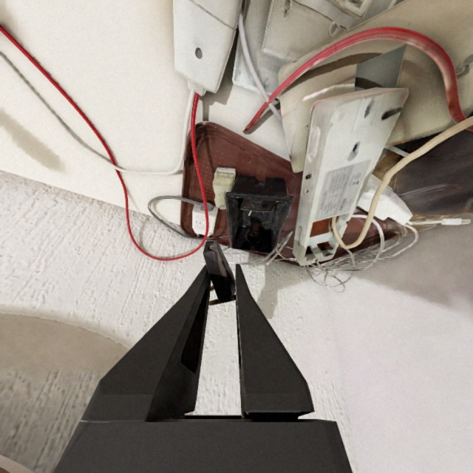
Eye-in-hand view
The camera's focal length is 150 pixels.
1. From the wrist camera, does the black box located at <265, 190> show up left or right of the gripper? Tell me briefly.
Right, that's it.
2. does the white plug located at <199, 43> fall within 30 centimetres of gripper tips
(Y/N)
Y
3. What's the distance from the claw tips to the white emergency light housing located at <366, 128>? Round it. Tell me briefly.
roughly 13 centimetres
4. After a 20 centimetres push forward along its pointing axis, is the end effector still shy of the black box located at <265, 190>? (Y/N)
N
